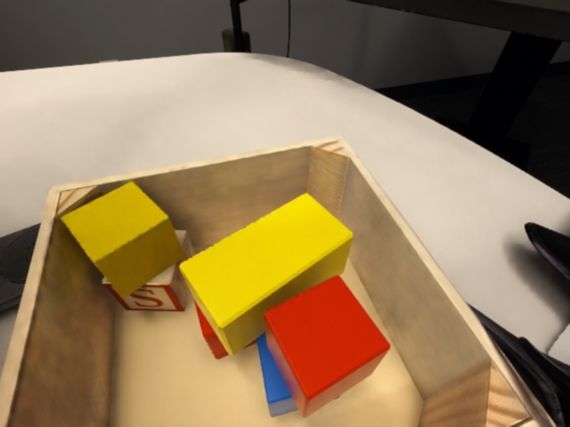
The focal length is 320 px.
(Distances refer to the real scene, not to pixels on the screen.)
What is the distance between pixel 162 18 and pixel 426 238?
1.39m

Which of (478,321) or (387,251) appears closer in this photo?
(478,321)

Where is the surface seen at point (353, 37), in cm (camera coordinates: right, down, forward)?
(32.2, -82.7, 147.0)

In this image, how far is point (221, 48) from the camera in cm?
135.2

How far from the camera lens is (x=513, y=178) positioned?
8.86 inches

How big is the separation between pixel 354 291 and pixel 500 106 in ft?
1.53

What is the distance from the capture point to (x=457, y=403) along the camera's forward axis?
0.10 metres

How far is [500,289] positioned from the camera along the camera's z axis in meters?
0.17

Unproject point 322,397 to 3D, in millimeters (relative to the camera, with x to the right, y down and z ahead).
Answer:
(11, 52, 89)

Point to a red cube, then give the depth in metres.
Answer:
(346, 341), 0.090 metres

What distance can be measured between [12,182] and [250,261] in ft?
0.70

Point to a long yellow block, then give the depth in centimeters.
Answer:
(239, 266), 10.6 centimeters

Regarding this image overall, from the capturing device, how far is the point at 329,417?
0.410 ft

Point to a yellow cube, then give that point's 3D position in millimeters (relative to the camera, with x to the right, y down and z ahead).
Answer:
(111, 235), at (-63, 8, 117)

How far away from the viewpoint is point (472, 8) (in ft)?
0.70

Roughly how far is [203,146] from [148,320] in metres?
0.14

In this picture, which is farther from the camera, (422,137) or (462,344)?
(422,137)

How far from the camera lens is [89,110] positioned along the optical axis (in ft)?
0.94

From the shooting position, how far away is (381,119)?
277 mm

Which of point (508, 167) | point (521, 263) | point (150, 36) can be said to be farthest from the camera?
point (150, 36)
